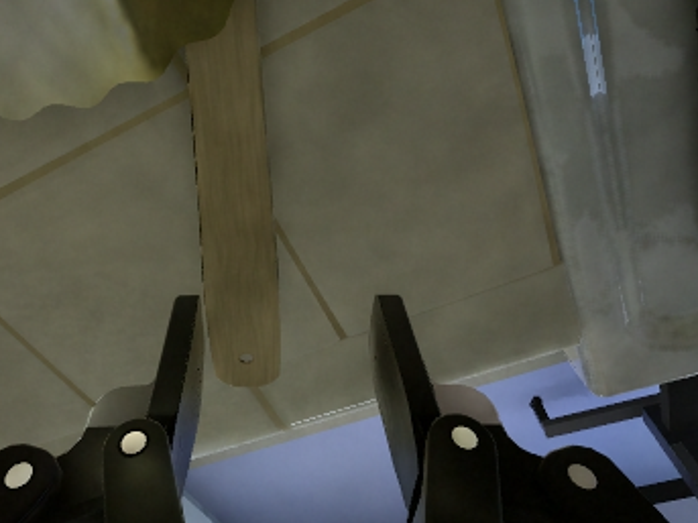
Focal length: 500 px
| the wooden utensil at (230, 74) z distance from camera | 0.124 m |
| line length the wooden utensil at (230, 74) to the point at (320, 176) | 0.040 m |
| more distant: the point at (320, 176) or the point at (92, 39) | the point at (320, 176) |
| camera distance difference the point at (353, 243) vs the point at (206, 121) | 0.035 m |
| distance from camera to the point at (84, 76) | 0.079 m |
